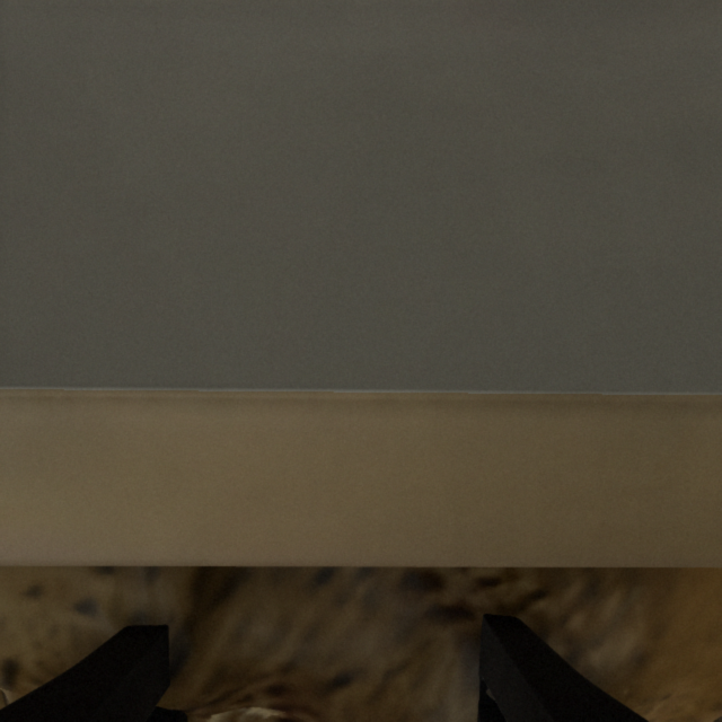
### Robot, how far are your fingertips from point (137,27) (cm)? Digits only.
10.4

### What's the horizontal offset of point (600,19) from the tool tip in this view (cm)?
4.9 to the right

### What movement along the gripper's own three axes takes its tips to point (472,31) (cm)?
2.4 to the right, 9.5 up, 3.1 forward

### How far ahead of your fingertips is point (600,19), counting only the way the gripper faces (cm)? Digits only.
4.2

